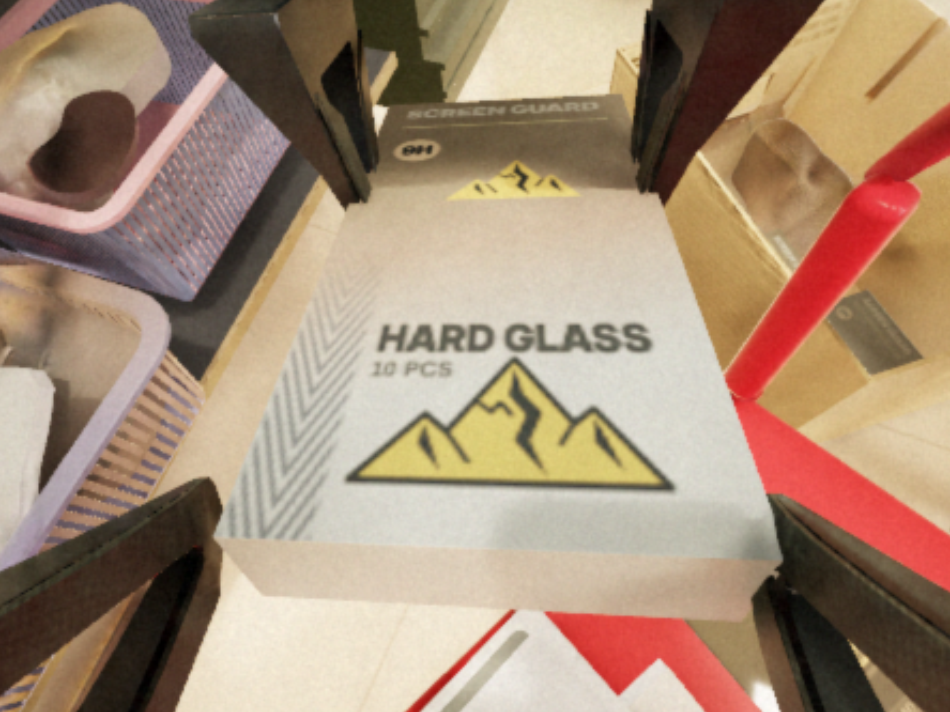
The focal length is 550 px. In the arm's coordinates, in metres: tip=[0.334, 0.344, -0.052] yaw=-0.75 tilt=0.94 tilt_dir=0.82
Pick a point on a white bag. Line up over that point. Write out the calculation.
White bag: at (3, 407)
Spot straight below the gripper: (476, 533)
Offset right in the picture ~ -0.305 m
Offset up in the picture ~ 0.089 m
Picture right, in the arm's axes = (cos(yaw), sin(yaw)) = (cos(-0.75), sin(-0.75)) = (0.732, -0.682)
Picture up, in the arm's axes = (-sin(yaw), cos(yaw)) = (0.682, 0.732)
Move = offset right * picture right + offset up * picture up = -0.305 * (0.732, -0.682) + 0.089 * (0.682, 0.732) = (-0.163, 0.273) m
Target = tip + move = (0.334, 0.344) + (-0.163, 0.273) = (0.171, 0.617) m
Length of the move = sqrt((-0.163)**2 + 0.273**2) = 0.318 m
Lined up to begin with (within 0.02 m)? 0.318 >= 0.02, so no
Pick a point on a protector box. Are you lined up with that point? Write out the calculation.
Protector box: at (465, 302)
Spot straight below the gripper: (476, 533)
Offset right in the picture ~ -0.004 m
Offset up in the picture ~ 0.051 m
Picture right, in the arm's axes = (cos(yaw), sin(yaw)) = (cos(-0.75), sin(-0.75)) = (0.732, -0.682)
Picture up, in the arm's axes = (-sin(yaw), cos(yaw)) = (0.682, 0.732)
Move = offset right * picture right + offset up * picture up = -0.004 * (0.732, -0.682) + 0.051 * (0.682, 0.732) = (0.032, 0.040) m
Target = tip + move = (0.334, 0.344) + (0.032, 0.040) = (0.366, 0.384) m
Length of the move = sqrt(0.032**2 + 0.040**2) = 0.051 m
Lined up (within 0.02 m)? 0.051 >= 0.02, so no
